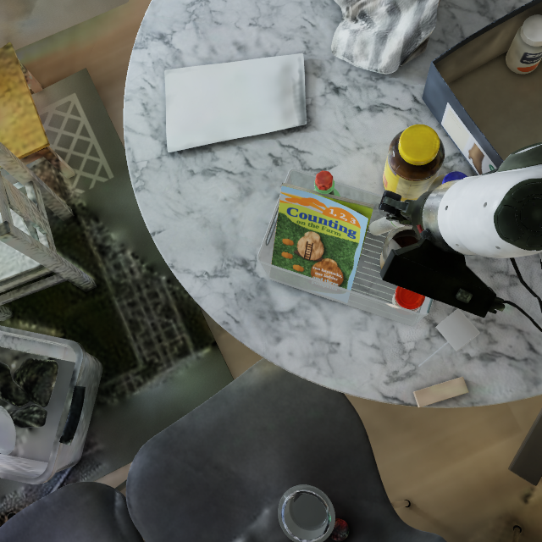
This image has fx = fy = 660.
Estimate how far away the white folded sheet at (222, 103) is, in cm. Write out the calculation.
Real size ≈ 24.0 cm
Edge pixels: (166, 111), (304, 94)
Size in pixels = √((304 - 166)² + (111 - 94)²) = 139 px
Distance = focal length · real size / size in pixels = 660 · 24.0 / 139 = 114.0 cm
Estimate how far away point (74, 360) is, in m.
1.74
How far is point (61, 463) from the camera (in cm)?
161.0
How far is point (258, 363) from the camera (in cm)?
133.4
